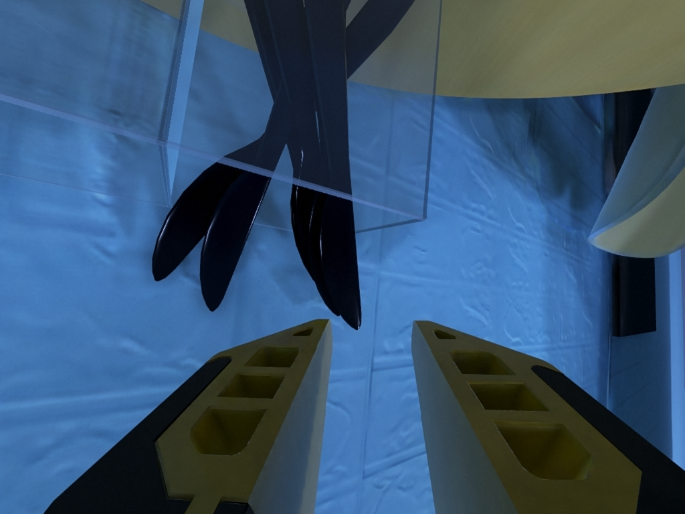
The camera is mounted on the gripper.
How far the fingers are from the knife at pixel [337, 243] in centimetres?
around 4.3 cm
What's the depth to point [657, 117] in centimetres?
around 26.8 cm
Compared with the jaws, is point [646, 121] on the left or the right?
right
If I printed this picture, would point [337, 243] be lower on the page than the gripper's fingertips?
no
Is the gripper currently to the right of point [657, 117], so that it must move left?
no
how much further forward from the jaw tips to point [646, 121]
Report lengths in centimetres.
around 27.7 cm
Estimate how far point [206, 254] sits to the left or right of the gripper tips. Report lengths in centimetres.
7.2 cm to the left
